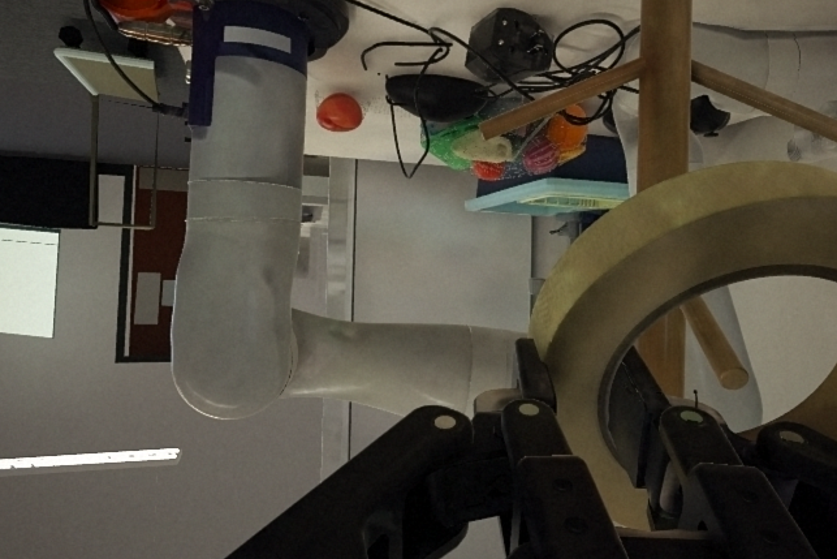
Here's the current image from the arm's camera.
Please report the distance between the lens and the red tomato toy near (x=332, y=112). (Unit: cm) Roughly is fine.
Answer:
75 cm
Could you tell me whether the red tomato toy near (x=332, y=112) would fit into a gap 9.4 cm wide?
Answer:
Yes
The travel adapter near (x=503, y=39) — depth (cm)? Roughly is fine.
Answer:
50 cm
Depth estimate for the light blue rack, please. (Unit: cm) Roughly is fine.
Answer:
106 cm
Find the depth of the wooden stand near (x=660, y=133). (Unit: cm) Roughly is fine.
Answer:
26 cm
